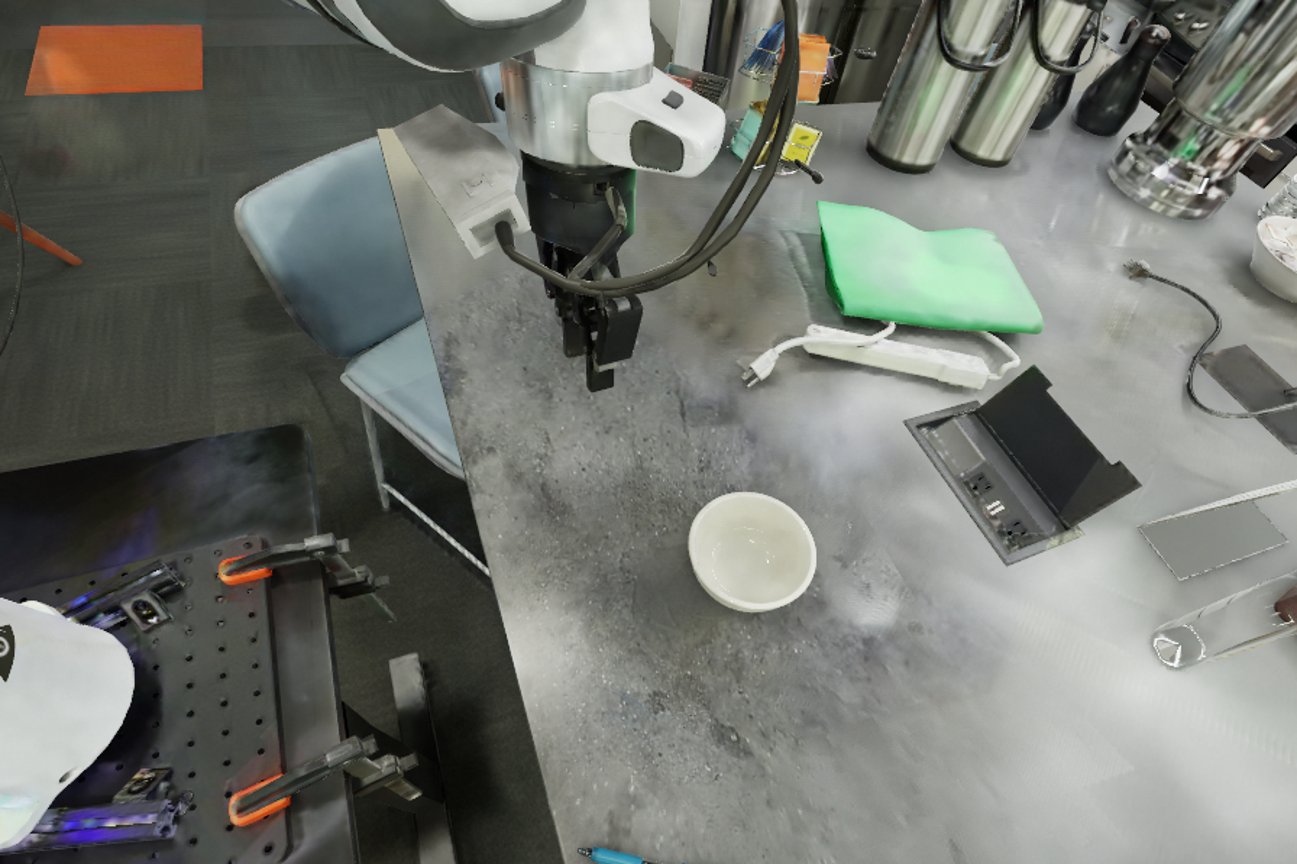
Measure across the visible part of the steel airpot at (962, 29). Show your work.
Actual size ≈ 16.6 cm
Opposite edges: (917, 11), (1011, 49)
Size in the image = √((1011 − 917)² + (49 − 11)²) = 101 px
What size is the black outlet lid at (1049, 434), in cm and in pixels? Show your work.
Actual size ≈ 19.7 cm
Opposite edges: (1009, 384), (1106, 506)
Size in the image = √((1106 − 1009)² + (506 − 384)²) = 156 px
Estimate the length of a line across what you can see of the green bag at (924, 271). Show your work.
Actual size ≈ 32.8 cm
Opposite edges: (823, 256), (1026, 287)
Size in the image = √((1026 − 823)² + (287 − 256)²) = 205 px
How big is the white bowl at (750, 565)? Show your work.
Actual size ≈ 13.1 cm
Opposite edges: (689, 552), (816, 552)
Size in the image = 816 − 689 = 127 px
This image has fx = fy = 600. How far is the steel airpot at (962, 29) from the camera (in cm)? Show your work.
Distance from the camera = focal length × actual size / size in the image = 600 × 16.6 / 101 = 98.6 cm
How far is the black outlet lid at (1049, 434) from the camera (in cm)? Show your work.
Distance from the camera = focal length × actual size / size in the image = 600 × 19.7 / 156 = 75.8 cm
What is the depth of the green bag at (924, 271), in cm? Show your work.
Distance from the camera = focal length × actual size / size in the image = 600 × 32.8 / 205 = 96.0 cm
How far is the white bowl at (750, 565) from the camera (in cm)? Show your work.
Distance from the camera = focal length × actual size / size in the image = 600 × 13.1 / 127 = 61.9 cm
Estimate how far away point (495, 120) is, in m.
1.362
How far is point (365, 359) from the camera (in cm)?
120.2
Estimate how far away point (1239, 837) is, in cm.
58.5
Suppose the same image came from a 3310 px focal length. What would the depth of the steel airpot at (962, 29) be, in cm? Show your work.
Distance from the camera = focal length × actual size / size in the image = 3310 × 16.6 / 101 = 544.0 cm
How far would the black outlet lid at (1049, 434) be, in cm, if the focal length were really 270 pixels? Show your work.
Distance from the camera = focal length × actual size / size in the image = 270 × 19.7 / 156 = 34.1 cm
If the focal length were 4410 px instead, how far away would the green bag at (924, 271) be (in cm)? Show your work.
Distance from the camera = focal length × actual size / size in the image = 4410 × 32.8 / 205 = 705.6 cm
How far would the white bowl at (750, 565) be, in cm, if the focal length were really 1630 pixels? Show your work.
Distance from the camera = focal length × actual size / size in the image = 1630 × 13.1 / 127 = 168.1 cm
